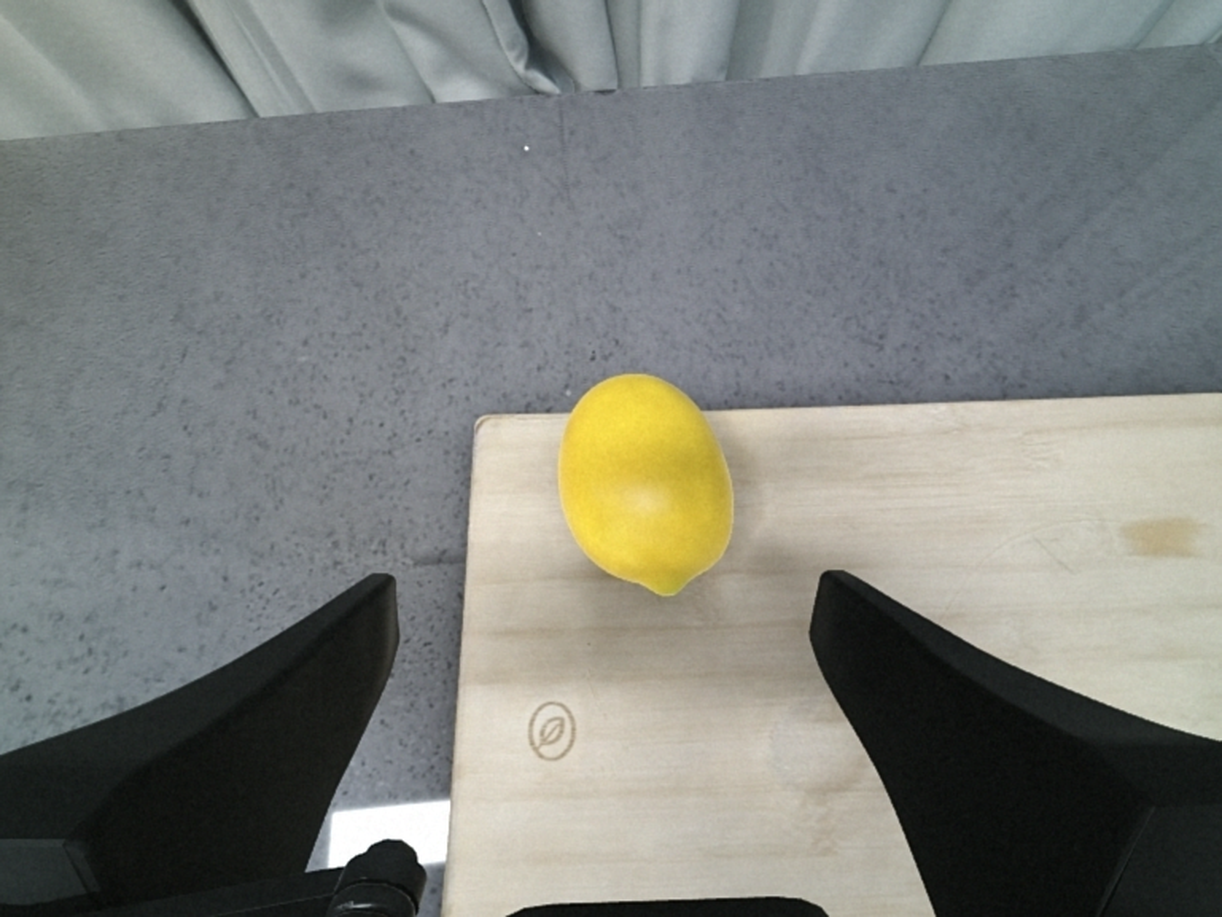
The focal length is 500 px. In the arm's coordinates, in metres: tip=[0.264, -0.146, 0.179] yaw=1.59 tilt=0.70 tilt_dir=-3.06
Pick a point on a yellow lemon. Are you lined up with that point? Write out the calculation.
Yellow lemon: at (629, 489)
Going straight down, the gripper lands at: (613, 618)
Gap right in the picture ≈ 0.007 m
Gap up in the picture ≈ 0.038 m
Picture right, in the arm's axes = (cos(yaw), sin(yaw)) = (cos(1.59), sin(1.59)) = (-0.019, 1.000)
Picture up, in the arm's axes = (-sin(yaw), cos(yaw)) = (-1.000, -0.019)
Move = gap right * picture right + gap up * picture up = 0.007 * (-0.019, 1.000) + 0.038 * (-1.000, -0.019) = (-0.038, 0.006) m
Goal = tip + move = (0.264, -0.146) + (-0.038, 0.006) = (0.226, -0.140) m
Length of the move = sqrt((-0.038)^2 + 0.006^2) = 0.038 m
Lined up (within 0.02 m)? 0.038 >= 0.02, so no
